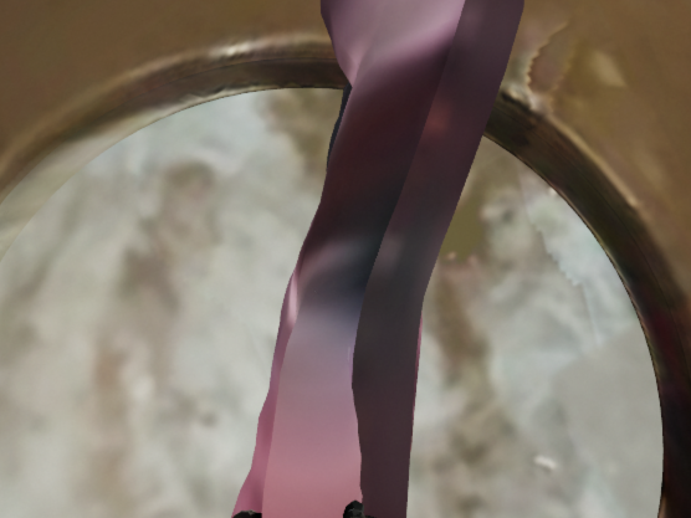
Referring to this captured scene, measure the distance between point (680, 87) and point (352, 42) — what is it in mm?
130

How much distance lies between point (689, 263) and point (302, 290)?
137mm

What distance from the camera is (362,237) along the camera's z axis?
10.5 cm

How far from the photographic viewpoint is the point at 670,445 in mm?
224

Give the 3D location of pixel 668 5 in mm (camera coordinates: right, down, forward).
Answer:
(81, -64, 226)

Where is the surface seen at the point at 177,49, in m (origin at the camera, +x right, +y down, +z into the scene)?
(-0.041, -0.051, 0.219)

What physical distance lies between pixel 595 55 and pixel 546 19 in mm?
15

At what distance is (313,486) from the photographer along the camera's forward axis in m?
0.09

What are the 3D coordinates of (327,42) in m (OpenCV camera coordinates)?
(-0.004, -0.053, 0.220)

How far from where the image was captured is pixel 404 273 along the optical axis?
104 mm

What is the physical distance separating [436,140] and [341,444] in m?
0.04

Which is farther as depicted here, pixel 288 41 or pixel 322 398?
pixel 288 41

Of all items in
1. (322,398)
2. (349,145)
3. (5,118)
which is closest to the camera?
(322,398)

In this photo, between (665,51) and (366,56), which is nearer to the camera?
(366,56)

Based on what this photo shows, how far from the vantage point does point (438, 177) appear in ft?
0.34

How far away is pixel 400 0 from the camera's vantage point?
0.11m

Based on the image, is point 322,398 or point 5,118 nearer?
point 322,398

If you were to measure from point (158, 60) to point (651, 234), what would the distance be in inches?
4.96

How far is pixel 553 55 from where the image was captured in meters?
0.22

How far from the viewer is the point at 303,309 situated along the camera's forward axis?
0.10m

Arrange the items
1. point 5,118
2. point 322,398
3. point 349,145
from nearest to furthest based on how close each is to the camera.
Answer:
point 322,398, point 349,145, point 5,118

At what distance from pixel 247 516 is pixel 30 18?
0.569ft

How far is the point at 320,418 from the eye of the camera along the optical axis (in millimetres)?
91
